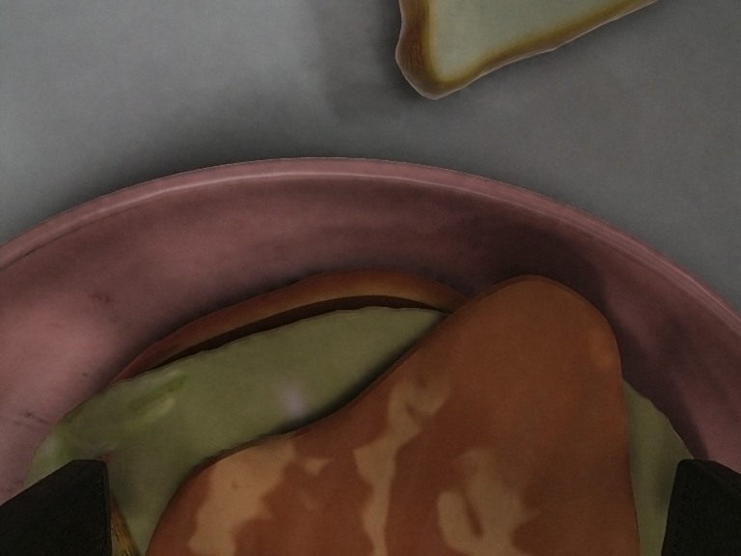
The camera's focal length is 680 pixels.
(1) What's the planar correction from the current tool axis to the point at (666, 19)? Measure in millimetres.
Solution: Right: 55 millimeters, up: 85 millimeters
(2) whats the distance to the point at (675, 37) from the gripper fingers
Measure in millimetres.
Solution: About 106 millimeters
(3) What side-to-side motion aligns the claw with the point at (397, 309)? Measure in millimetres.
Solution: Right: 2 millimeters
